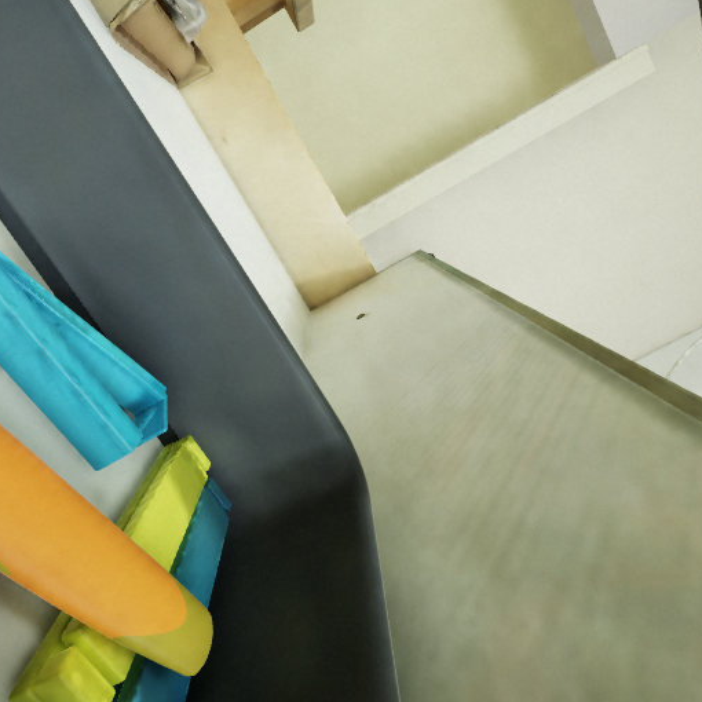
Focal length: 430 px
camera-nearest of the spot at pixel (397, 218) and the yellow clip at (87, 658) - The yellow clip at (87, 658).
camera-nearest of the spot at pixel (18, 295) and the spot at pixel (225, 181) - The spot at pixel (18, 295).
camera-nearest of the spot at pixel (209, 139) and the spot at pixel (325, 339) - The spot at pixel (325, 339).
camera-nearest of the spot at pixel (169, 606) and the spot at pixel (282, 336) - The spot at pixel (169, 606).
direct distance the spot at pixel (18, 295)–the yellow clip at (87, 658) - 2.7 in.
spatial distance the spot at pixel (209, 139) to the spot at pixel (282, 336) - 17.0 in.
